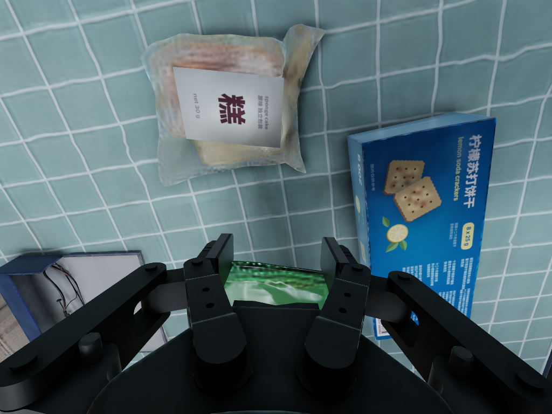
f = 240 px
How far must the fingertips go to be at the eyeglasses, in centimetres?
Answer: Roughly 27.8 cm.
